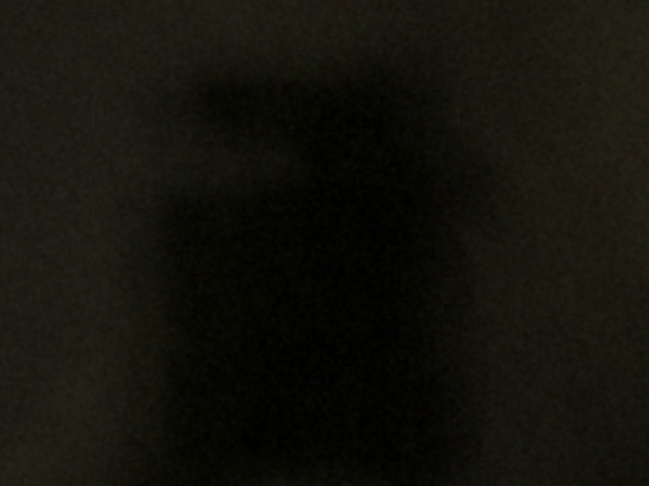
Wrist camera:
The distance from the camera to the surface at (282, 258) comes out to 0.230 m.
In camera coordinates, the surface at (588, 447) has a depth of 0.236 m.
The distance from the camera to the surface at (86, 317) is 0.231 m.
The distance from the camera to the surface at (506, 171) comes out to 0.230 m.
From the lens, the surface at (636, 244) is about 0.232 m away.
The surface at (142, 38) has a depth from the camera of 0.225 m.
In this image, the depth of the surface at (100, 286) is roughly 0.230 m.
